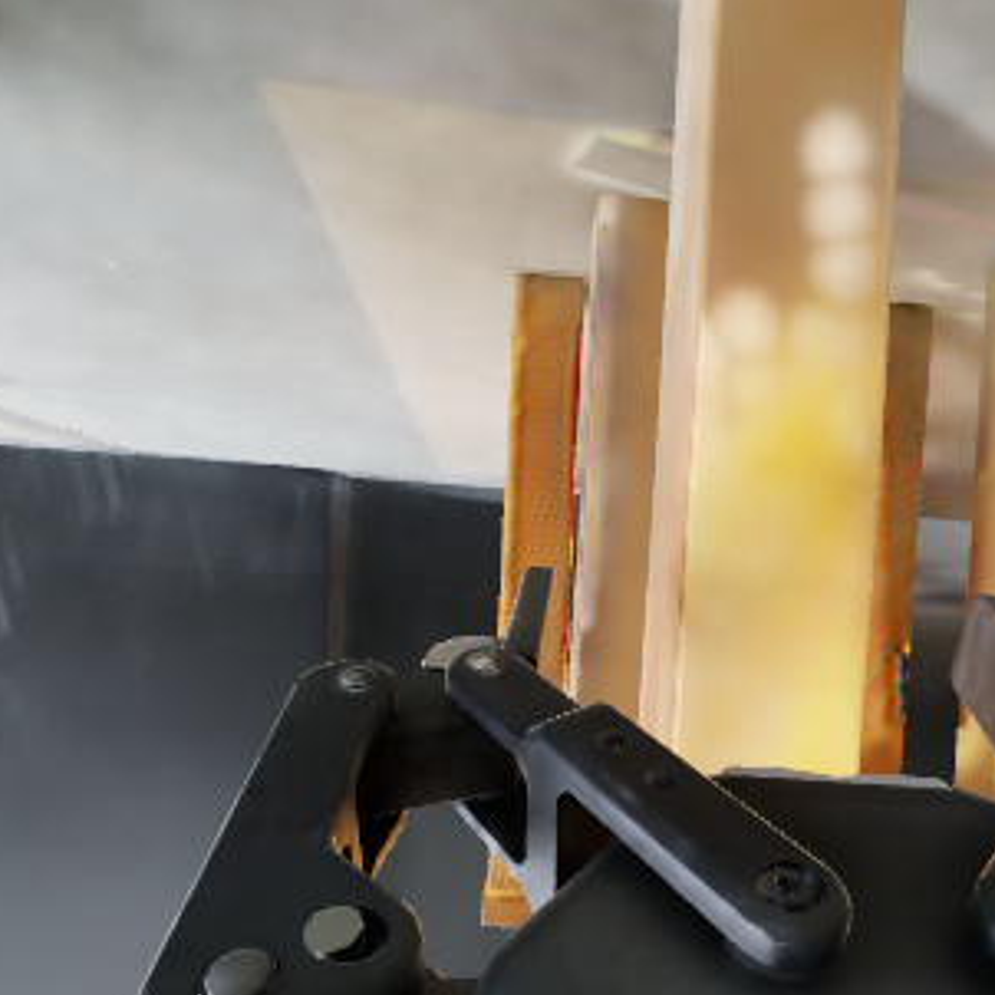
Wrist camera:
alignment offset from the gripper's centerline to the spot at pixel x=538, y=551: left 3.6 inches, down 5.2 inches
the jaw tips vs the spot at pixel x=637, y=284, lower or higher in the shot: lower
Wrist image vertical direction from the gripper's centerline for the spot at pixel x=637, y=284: up
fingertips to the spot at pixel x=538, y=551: 14.3 inches
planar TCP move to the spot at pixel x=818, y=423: right 0.5 inches, up 1.4 inches
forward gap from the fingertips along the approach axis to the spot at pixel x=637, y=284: 11.3 inches
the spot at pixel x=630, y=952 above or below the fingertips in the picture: below
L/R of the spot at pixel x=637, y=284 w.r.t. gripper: left
